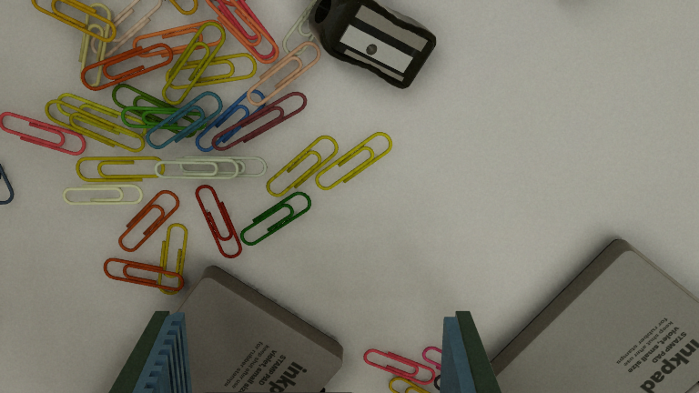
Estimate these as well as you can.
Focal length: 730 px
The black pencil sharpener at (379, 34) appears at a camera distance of 210 mm.
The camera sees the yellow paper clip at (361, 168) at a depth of 239 mm.
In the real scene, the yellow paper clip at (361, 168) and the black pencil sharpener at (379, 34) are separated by 48 mm, point to point.
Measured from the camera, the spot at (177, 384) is 171 mm away.
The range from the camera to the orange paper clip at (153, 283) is 254 mm.
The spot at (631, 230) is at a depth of 249 mm.
